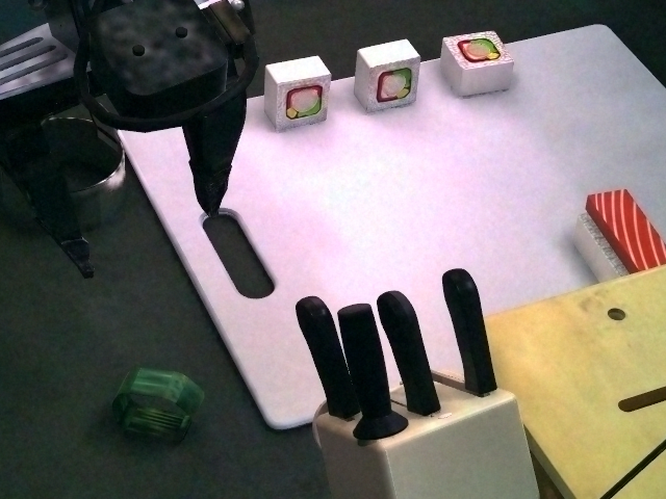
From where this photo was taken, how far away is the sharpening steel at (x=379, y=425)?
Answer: approximately 71.7 cm
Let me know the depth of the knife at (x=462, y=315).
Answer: approximately 73.6 cm
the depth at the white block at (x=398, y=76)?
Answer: approximately 108.6 cm
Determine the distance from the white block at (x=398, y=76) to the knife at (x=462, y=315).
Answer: approximately 37.7 cm
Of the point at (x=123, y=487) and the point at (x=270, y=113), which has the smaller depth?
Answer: the point at (x=123, y=487)
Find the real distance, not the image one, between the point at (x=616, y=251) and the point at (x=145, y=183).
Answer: approximately 28.7 cm
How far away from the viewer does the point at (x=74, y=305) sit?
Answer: approximately 95.7 cm
